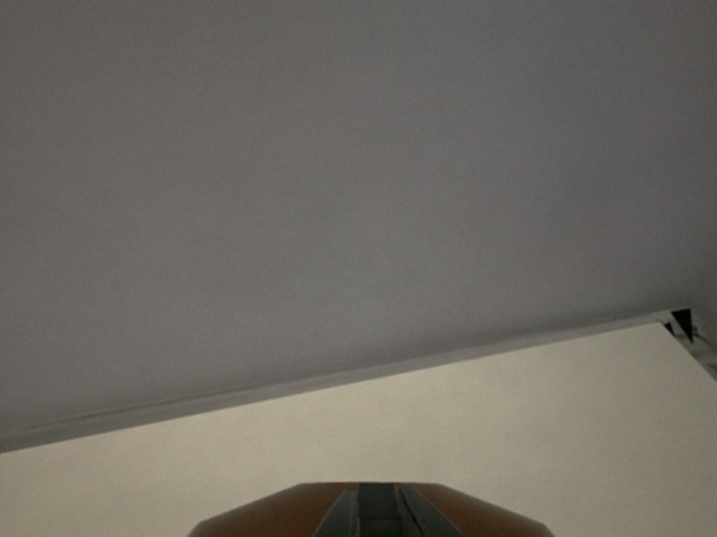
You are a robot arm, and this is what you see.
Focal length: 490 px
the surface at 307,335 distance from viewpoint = 530 millimeters
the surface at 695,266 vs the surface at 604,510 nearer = the surface at 604,510
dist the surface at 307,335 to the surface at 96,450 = 240 millimeters
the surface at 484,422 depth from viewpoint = 520 millimeters
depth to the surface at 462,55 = 364 millimeters
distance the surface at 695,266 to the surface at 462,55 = 441 millimeters
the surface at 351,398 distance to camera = 542 millimeters
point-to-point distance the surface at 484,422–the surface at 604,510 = 130 millimeters
